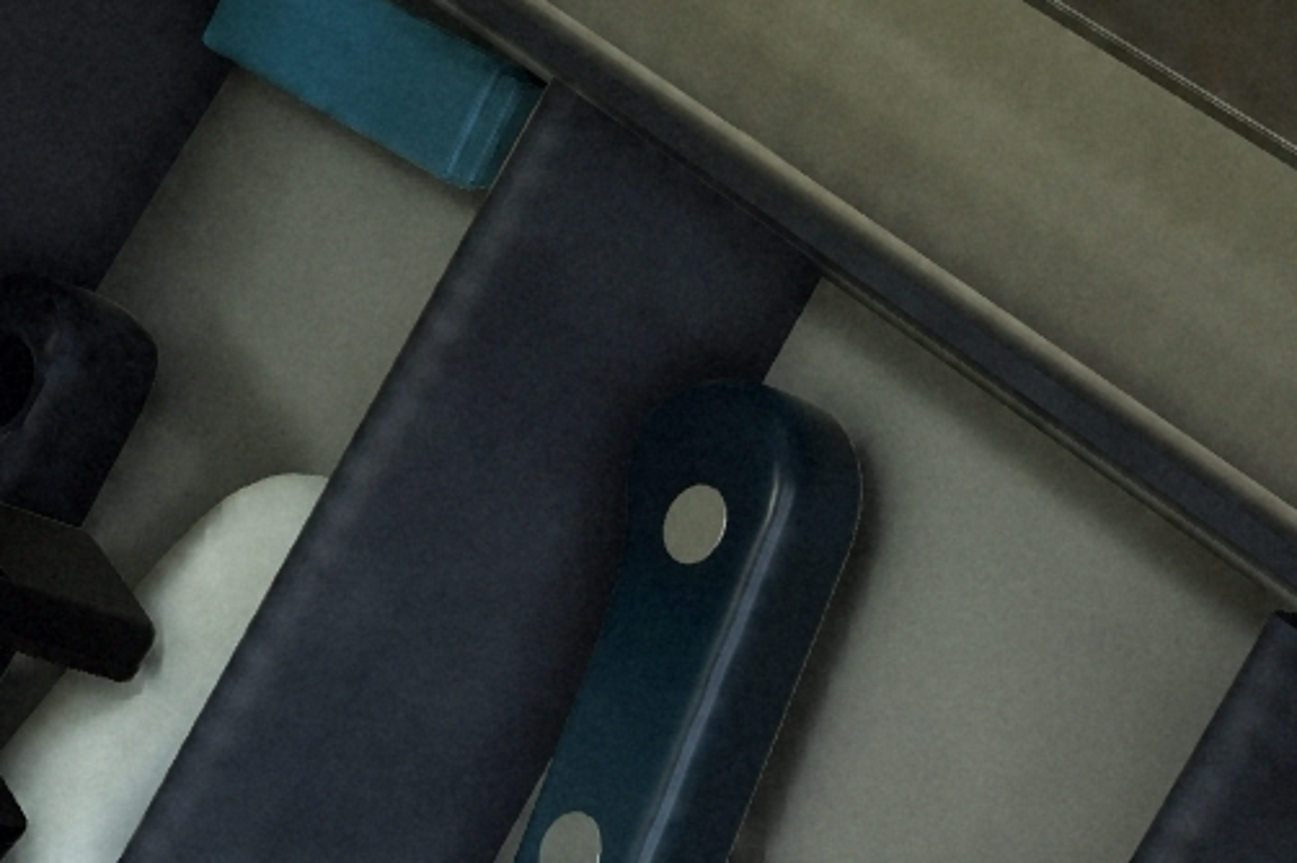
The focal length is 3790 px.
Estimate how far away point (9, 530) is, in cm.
40.0
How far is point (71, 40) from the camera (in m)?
0.447
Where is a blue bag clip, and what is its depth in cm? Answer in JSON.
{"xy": [311, 21], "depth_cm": 43.2}
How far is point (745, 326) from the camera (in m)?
0.380
